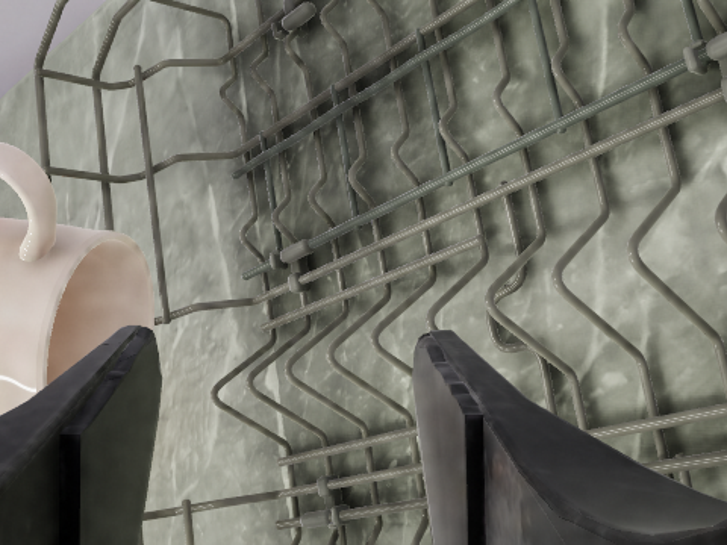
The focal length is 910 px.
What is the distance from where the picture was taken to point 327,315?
17.96 inches

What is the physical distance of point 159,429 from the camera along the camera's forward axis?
0.57 m

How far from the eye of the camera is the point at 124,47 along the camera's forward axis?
0.62m

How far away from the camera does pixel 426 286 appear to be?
39.1 cm

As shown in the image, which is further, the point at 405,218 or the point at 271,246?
the point at 271,246

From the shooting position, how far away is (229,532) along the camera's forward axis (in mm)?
509

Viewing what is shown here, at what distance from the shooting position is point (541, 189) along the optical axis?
1.200 feet

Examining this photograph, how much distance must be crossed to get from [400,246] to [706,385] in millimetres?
156

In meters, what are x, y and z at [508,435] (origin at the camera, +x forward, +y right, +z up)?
(0.102, 0.016, -0.018)

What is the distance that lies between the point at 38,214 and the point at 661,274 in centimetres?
22.1

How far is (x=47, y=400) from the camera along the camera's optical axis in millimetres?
111

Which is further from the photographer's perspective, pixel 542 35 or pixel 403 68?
pixel 403 68

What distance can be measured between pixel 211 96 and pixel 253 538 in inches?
10.03

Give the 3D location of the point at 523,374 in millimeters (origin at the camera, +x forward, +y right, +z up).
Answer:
(369, 64, -41)

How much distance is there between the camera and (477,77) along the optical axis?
392 mm

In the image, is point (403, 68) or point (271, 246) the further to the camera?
point (271, 246)

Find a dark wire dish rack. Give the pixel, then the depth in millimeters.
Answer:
[299,283], 457 millimeters

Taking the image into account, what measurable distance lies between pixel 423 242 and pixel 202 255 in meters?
0.18
